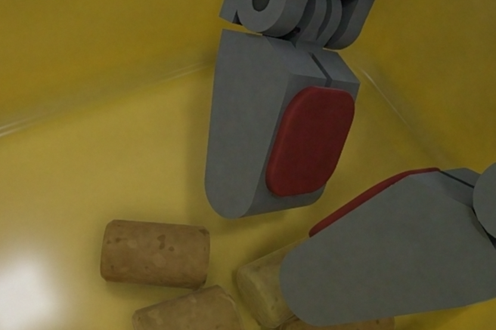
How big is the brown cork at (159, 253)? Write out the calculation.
True size ≈ 3.4 cm
Opposite edges: (101, 249), (209, 258)
Apparent size = √((209 - 101)² + (258 - 249)²) = 108 px
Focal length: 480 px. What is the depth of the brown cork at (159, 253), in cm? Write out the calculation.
Depth = focal length × true size / apparent size = 480 × 3.4 / 108 = 15.1 cm
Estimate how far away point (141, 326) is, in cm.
13.8
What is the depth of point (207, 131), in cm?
19.8
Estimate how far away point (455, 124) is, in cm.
19.5
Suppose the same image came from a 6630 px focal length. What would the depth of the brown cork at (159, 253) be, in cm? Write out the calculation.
Depth = focal length × true size / apparent size = 6630 × 3.4 / 108 = 208.7 cm
